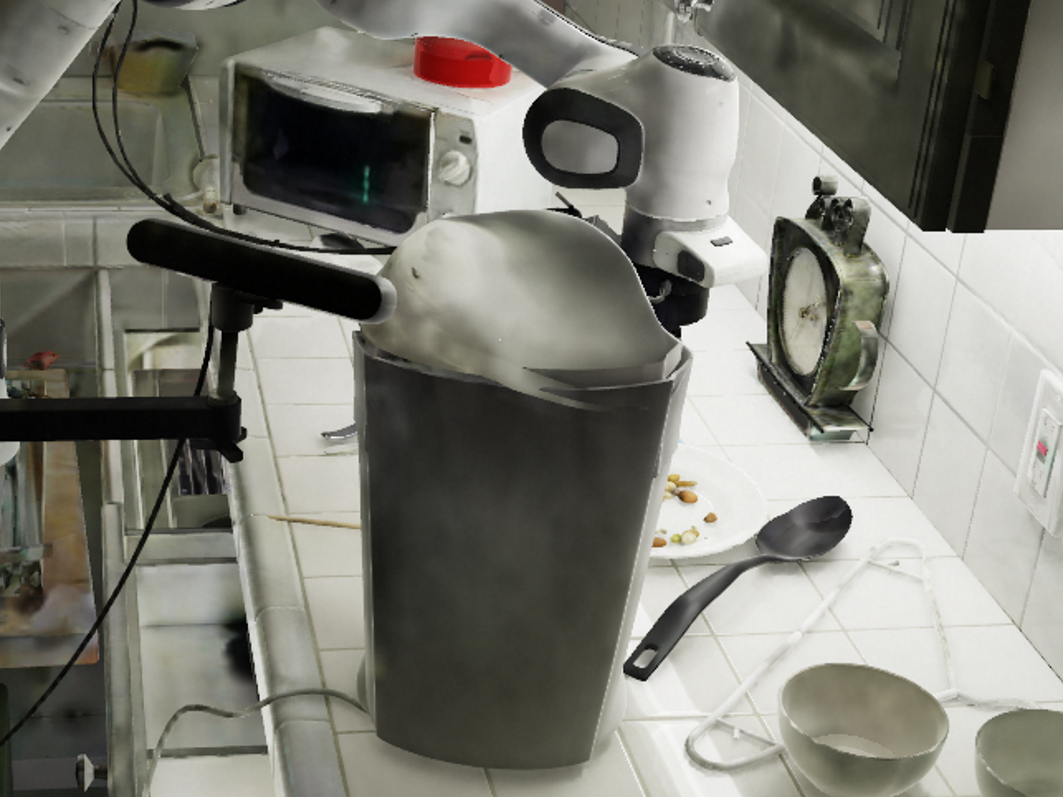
(1) Which lies at the greater depth: the dark green dial instrument or the coffee maker near x=549, y=351? Return JSON.
Solution: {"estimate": "dark green dial instrument"}
(2) Next: overall length of the coffee maker near x=549, y=351. [cm] Return JSON.
Solution: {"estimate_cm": 40}
(3) How wide is the coffee maker near x=549, y=351 in cm? Return JSON.
Solution: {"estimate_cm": 21}
(4) Which sits further from the lens, the smaller white bowl near x=820, y=716 or the black serving spoon near x=827, y=528? Return JSON.
Solution: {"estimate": "black serving spoon"}
(5) Distance from the smaller white bowl near x=820, y=716 to the dark green dial instrument near x=809, y=280 in cm? Return JSON.
Solution: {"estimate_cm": 60}
